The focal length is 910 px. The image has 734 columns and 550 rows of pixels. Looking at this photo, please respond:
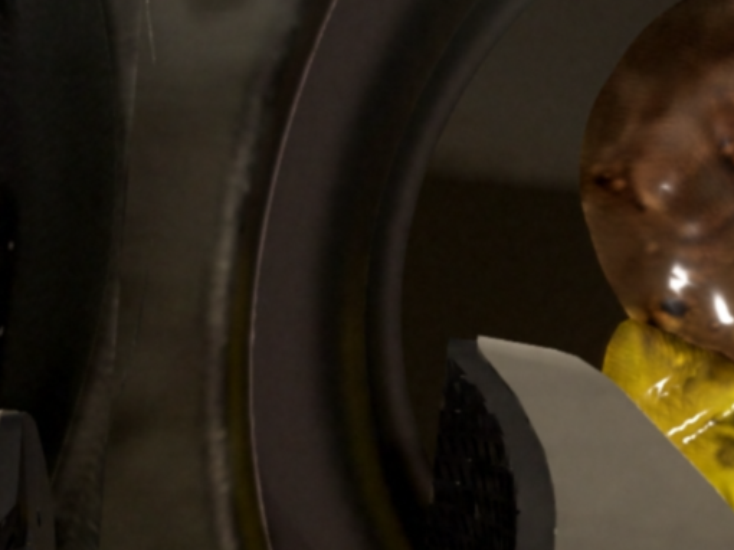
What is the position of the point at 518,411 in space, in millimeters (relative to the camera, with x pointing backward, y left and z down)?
(-68, -11, 10)

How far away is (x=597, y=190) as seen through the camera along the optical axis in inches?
13.06

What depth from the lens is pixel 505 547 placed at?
0.066m

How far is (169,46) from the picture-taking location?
172mm

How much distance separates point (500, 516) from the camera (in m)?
0.067

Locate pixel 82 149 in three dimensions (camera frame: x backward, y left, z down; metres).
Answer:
(-0.210, 0.066, -0.029)

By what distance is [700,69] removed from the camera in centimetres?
31.8

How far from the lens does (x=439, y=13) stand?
265mm

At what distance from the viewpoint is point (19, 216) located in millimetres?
240

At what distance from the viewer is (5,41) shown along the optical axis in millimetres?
244

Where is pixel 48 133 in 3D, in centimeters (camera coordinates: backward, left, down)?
(-22.7, 8.0, -3.5)

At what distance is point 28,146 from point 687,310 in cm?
23.2

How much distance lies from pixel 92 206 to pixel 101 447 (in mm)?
57

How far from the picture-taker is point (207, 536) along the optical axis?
18.5cm
